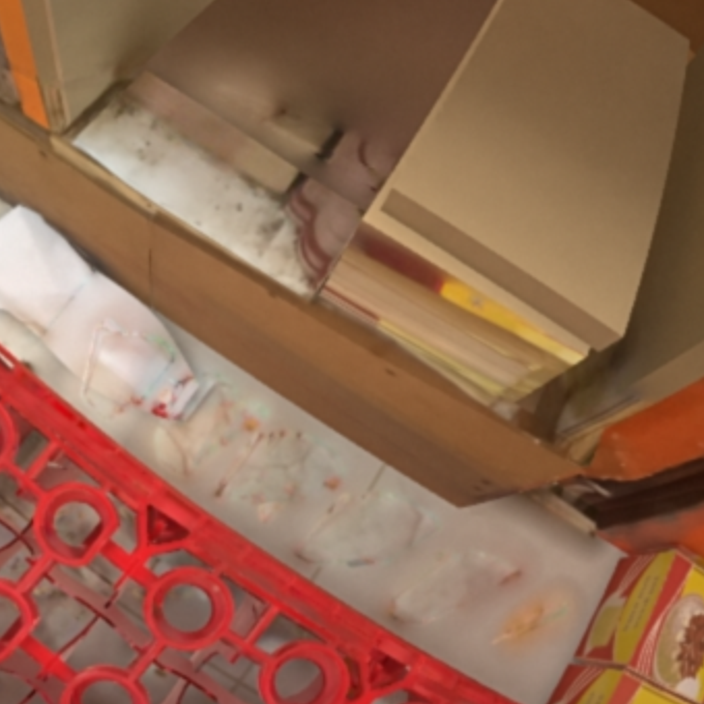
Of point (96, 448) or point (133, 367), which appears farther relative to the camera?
point (133, 367)

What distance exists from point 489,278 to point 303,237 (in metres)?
0.128

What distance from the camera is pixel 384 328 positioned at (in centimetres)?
40.2

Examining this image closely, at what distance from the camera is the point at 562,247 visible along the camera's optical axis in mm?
331

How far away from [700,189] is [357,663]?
1.046 feet

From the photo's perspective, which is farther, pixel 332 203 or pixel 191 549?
pixel 332 203

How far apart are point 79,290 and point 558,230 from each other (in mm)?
391

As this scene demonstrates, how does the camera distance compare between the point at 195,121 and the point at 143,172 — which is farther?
the point at 195,121

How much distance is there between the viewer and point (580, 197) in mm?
345

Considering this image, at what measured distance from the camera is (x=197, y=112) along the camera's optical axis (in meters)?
0.426

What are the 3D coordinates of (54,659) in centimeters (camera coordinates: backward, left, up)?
(-28.6, 13.4, -15.9)

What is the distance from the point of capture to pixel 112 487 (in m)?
0.309

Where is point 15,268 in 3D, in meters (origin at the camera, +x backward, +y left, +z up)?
(-0.518, 0.287, 0.065)

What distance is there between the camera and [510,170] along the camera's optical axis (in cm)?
33.8

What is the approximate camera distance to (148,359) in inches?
21.04

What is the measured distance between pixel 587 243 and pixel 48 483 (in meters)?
0.319

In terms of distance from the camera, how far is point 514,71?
1.197 ft
